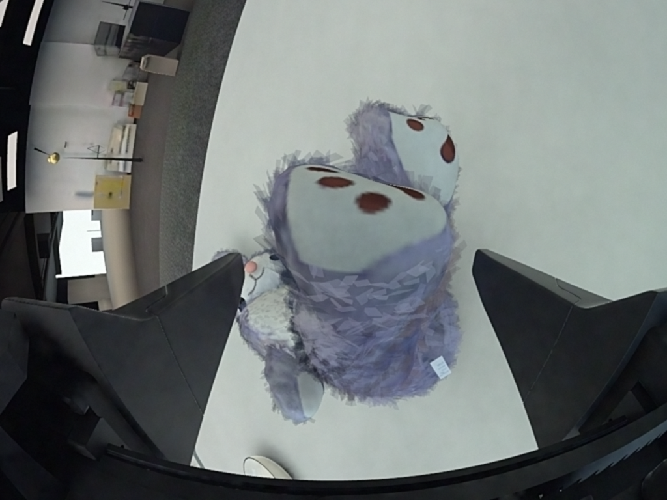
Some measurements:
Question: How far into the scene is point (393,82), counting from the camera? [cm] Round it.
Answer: ~25 centimeters

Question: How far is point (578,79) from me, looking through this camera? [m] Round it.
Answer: ~0.14 meters

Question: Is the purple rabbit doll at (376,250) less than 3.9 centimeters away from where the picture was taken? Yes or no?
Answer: no

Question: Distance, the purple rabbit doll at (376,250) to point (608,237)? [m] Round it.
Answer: ~0.17 meters

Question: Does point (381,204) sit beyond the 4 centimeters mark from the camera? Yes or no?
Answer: yes

